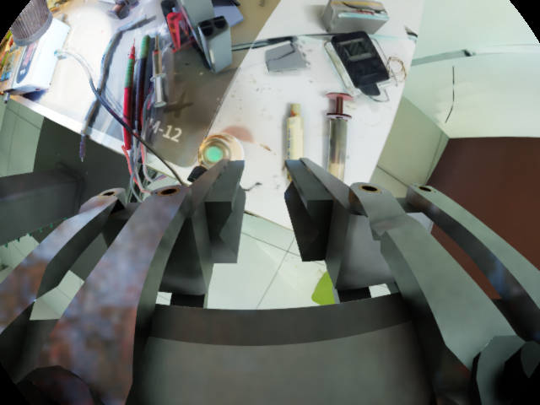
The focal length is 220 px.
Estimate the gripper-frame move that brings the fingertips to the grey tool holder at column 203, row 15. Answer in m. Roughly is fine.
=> left by 0.05 m / up by 0.14 m / forward by 0.09 m
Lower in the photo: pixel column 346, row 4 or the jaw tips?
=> the jaw tips
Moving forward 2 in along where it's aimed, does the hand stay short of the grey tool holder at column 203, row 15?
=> yes
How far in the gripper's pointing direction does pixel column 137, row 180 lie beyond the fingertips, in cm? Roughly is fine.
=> 14 cm
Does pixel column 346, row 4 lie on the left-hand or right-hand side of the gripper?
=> right
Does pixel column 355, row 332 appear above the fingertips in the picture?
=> no
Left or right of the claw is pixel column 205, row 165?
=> left
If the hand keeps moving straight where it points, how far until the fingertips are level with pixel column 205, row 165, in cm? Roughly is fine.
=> 7 cm
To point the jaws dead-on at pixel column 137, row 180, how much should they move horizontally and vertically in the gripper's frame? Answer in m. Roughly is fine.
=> left by 0.16 m / down by 0.04 m
